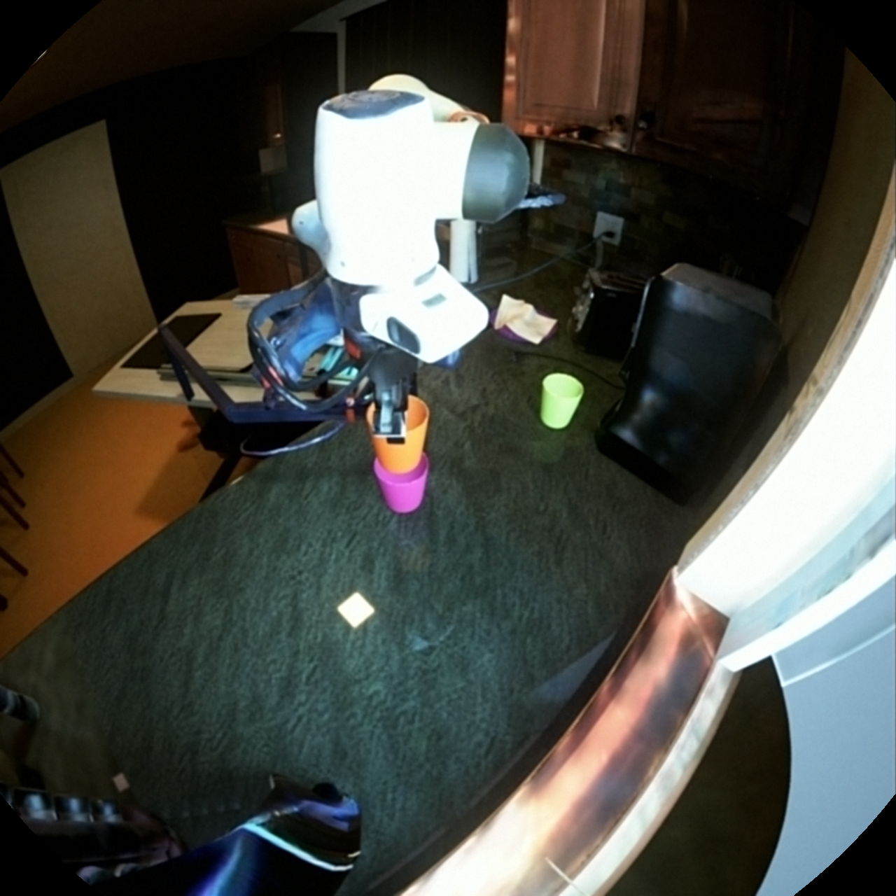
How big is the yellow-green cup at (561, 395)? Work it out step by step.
Actual size ≈ 10.4 cm
Opposite edges: (558, 428), (564, 374)
Size in pixels = sqrt((564 - 558)^2 + (428 - 374)^2) = 54 px
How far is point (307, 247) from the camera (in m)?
1.719
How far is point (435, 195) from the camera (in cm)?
22.7
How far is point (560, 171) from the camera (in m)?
1.248
